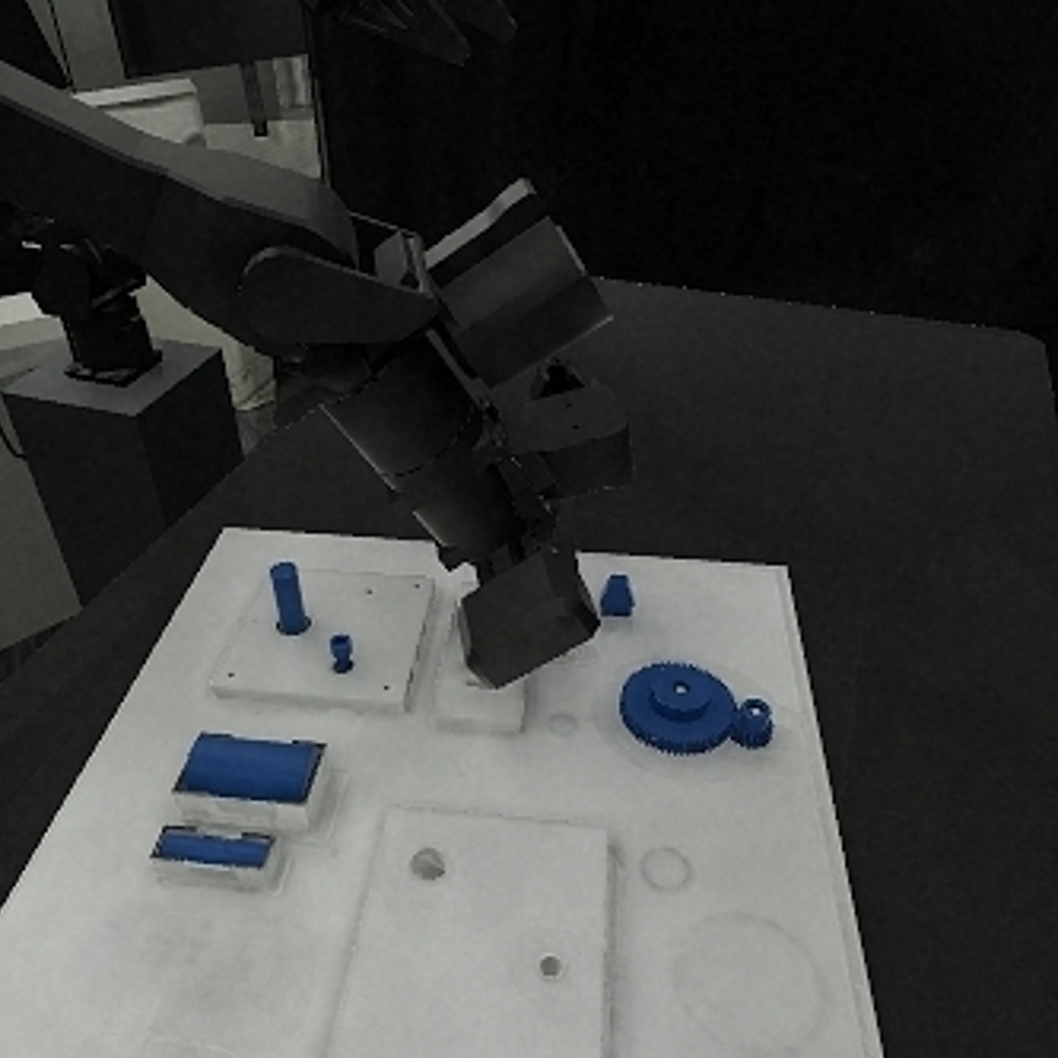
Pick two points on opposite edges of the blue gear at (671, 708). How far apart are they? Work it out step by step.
True size ≈ 6.3 cm
Opposite edges: (620, 708), (736, 708)
Size in the image = 736 - 620 = 116 px
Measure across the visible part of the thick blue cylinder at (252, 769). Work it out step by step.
True size ≈ 6.0 cm
Opposite edges: (188, 763), (310, 775)
Size in the image = √((310 - 188)² + (775 - 763)²) = 123 px
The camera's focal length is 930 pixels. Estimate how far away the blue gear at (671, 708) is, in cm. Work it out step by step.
Distance = focal length × true size / size in the image = 930 × 6.3 / 116 = 50.5 cm
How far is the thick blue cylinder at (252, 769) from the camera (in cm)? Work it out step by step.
Distance = focal length × true size / size in the image = 930 × 6.0 / 123 = 45.4 cm
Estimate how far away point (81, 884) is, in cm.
43.1
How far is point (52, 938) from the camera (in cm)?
41.0
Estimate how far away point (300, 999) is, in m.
0.39
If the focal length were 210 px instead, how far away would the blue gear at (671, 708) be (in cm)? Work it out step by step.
Distance = focal length × true size / size in the image = 210 × 6.3 / 116 = 11.4 cm
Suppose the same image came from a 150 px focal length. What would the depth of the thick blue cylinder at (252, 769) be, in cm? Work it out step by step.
Distance = focal length × true size / size in the image = 150 × 6.0 / 123 = 7.3 cm
